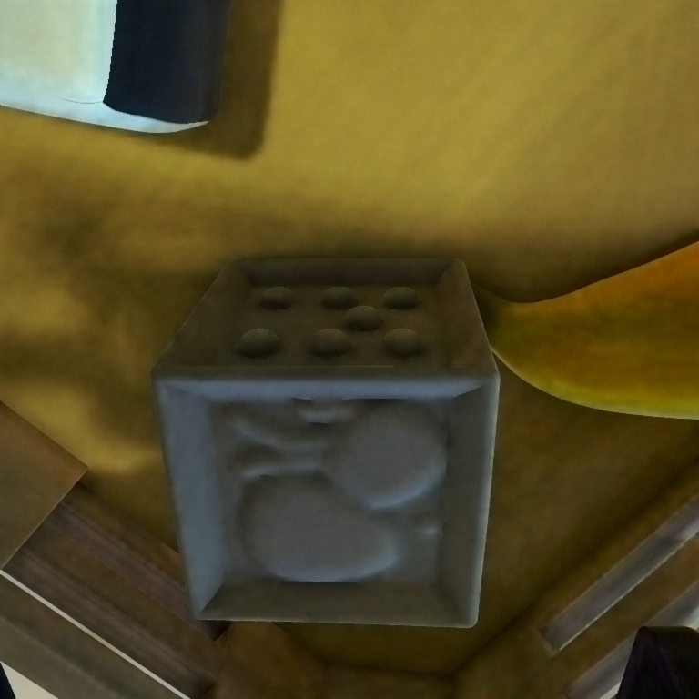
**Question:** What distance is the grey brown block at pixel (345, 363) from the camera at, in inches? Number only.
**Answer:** 4.3

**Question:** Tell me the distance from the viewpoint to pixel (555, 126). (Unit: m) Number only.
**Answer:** 0.147

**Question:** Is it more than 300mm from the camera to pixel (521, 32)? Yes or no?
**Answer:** No.

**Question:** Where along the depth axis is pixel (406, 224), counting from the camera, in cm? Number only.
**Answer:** 15.3

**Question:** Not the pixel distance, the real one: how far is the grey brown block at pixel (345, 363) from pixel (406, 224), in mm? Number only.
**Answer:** 57

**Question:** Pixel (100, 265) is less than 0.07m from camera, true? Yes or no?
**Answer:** No.

